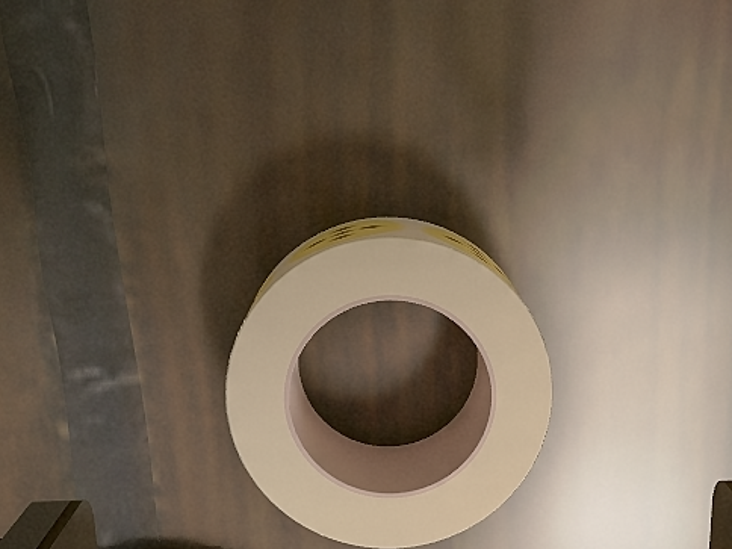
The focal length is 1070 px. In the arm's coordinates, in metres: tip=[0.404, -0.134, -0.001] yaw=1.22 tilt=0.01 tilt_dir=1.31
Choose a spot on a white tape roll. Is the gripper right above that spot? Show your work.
White tape roll: pixel (499, 439)
Where the gripper would land: (394, 377)
Gap right in the image ≈ 0.019 m
Gap up in the image ≈ -0.006 m
Image right, in the arm's axes = (cos(yaw), sin(yaw)) = (cos(1.22), sin(1.22)) = (0.344, 0.939)
Image up, in the arm's axes = (-sin(yaw), cos(yaw)) = (-0.939, 0.344)
Move = gap right × image right + gap up × image up = 0.019 × (0.344, 0.939) + (-0.006) × (-0.939, 0.344) = (0.012, 0.016) m
Target = tip + move = (0.404, -0.134) + (0.012, 0.016) = (0.416, -0.118) m
Length of the move = √(0.012² + 0.016²) = 0.02000 m
Lined up (within 0.02 m)? 0.02000 ≥ 0.02, so no
